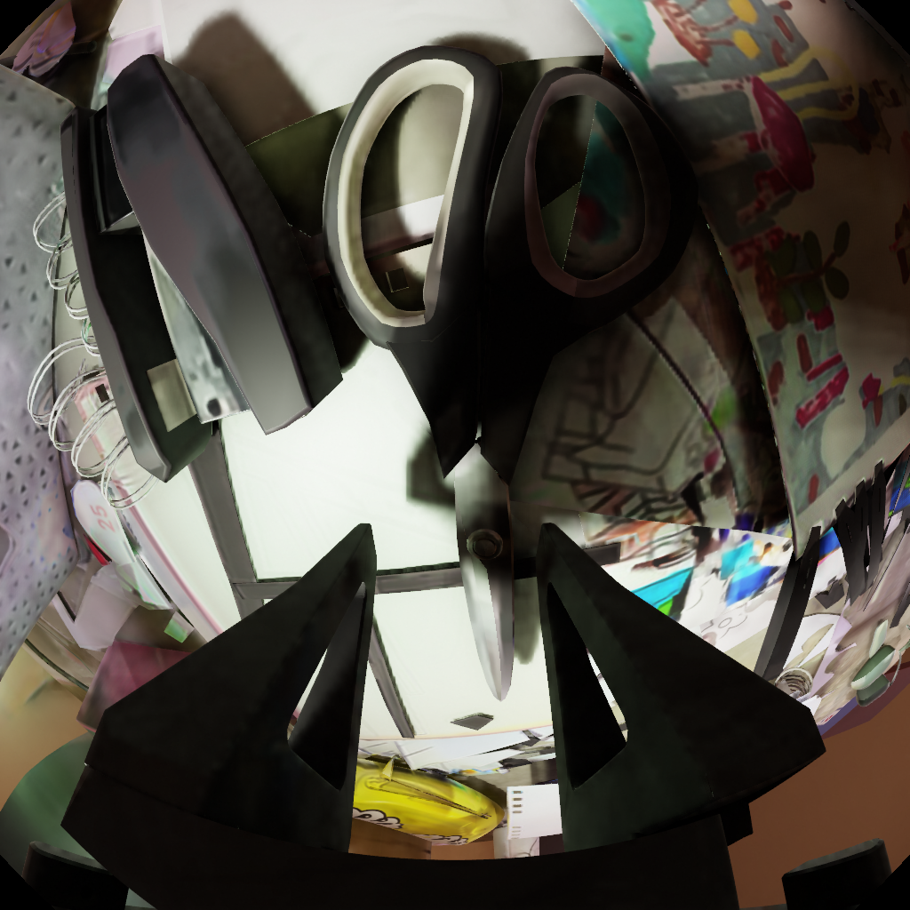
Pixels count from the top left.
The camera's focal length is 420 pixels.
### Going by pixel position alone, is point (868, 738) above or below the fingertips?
Below

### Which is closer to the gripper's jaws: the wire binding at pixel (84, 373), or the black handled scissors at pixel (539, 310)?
The black handled scissors

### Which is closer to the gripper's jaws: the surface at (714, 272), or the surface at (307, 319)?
The surface at (307, 319)

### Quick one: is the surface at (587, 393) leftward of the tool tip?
No

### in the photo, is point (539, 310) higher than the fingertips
Yes

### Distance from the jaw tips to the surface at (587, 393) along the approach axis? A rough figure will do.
Roughly 2 cm

